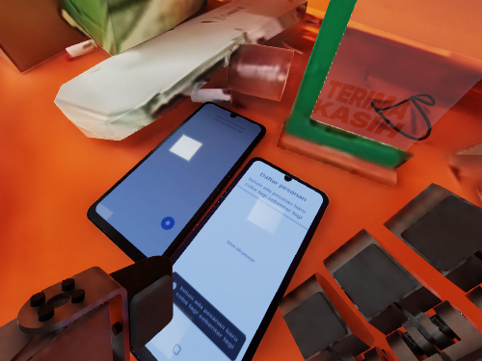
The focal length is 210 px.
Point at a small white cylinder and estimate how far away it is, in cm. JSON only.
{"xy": [220, 93], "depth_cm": 24.0}
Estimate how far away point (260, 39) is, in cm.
29.9
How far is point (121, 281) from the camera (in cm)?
8.3
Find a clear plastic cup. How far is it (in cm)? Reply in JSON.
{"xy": [263, 65], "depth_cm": 21.8}
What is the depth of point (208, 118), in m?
0.229
